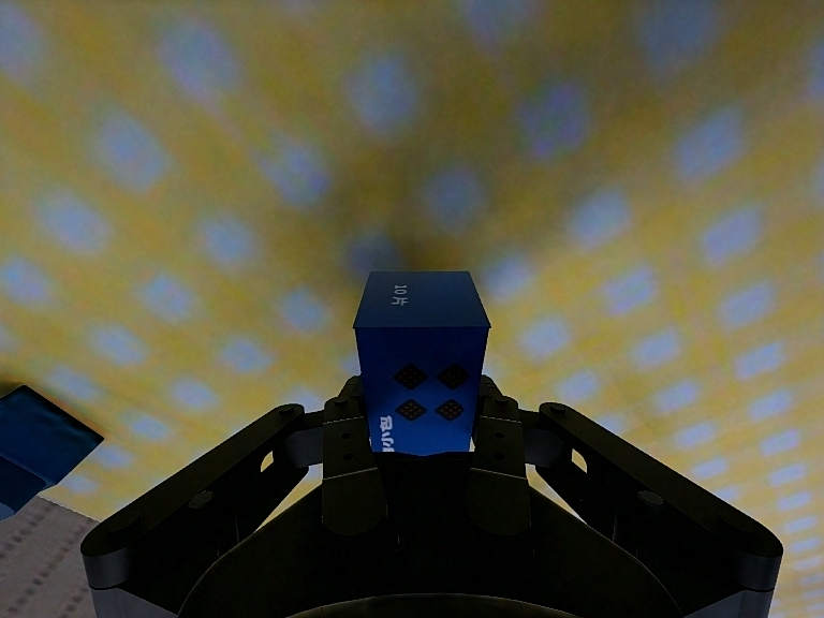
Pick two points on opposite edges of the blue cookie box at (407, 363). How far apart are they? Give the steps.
Actual size ≈ 4.5 cm
Opposite edges: (359, 363), (483, 363)
Apparent size = 483 − 359 = 124 px
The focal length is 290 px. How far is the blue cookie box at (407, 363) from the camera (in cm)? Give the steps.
Distance from the camera = focal length × actual size / apparent size = 290 × 4.5 / 124 = 10.5 cm
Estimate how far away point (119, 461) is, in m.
0.248
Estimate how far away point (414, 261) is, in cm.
17.0
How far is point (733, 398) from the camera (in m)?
0.226
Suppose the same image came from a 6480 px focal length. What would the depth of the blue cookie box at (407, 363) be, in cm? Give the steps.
Distance from the camera = focal length × actual size / apparent size = 6480 × 4.5 / 124 = 235.2 cm
